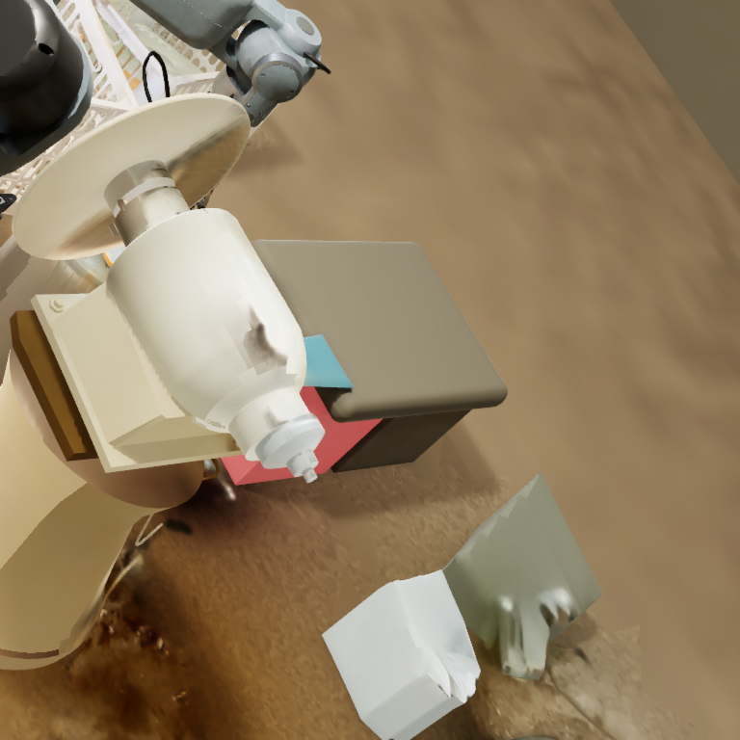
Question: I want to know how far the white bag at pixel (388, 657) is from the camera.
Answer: It's about 2.31 meters away.

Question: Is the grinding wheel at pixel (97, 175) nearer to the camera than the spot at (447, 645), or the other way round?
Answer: The grinding wheel at pixel (97, 175) is closest.

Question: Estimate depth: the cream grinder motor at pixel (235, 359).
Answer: Close to 1.75 meters.

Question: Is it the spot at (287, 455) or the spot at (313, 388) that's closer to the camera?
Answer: The nearer one is the spot at (287, 455).

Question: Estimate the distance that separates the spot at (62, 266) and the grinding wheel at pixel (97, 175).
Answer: I'd say 0.36 meters.

